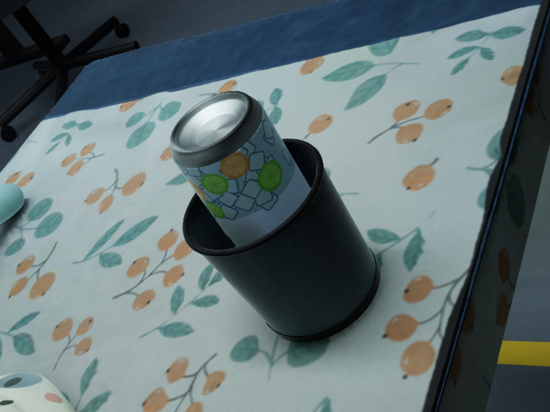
[request] Which sits further from the lens, the dark cylindrical container seen at x=337, y=279 or pixel x=530, y=14?
[reply] Pixel x=530, y=14 is the more distant one.
[request] So how far away from us is pixel x=523, y=203 in this picture? Roughly is fine.
[reply] Depth: 55 cm.
[request] What is the depth value of pixel x=324, y=42? Roughly is fine.
[reply] The depth is 77 cm.
[request] how far away is pixel x=170, y=111 from the camera in this shot
Roughly is fine.
[reply] Roughly 82 cm.
[request] In terms of distance from the camera, does pixel x=419, y=153 exceed pixel x=71, y=261? (Y/N)
[reply] N
